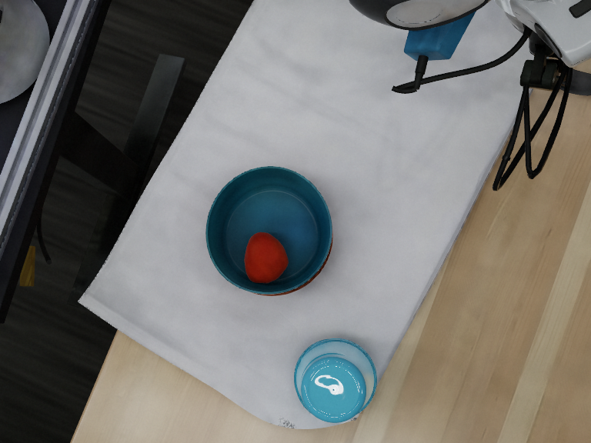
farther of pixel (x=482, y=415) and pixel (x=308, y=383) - Pixel (x=482, y=415).
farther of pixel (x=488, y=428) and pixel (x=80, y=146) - Pixel (x=80, y=146).
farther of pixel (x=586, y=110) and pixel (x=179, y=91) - Pixel (x=179, y=91).
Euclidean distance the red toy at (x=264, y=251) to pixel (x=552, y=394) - 32.0cm.
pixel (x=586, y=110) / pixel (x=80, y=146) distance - 86.0cm.
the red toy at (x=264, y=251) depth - 77.1cm.
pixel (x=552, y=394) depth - 81.0cm.
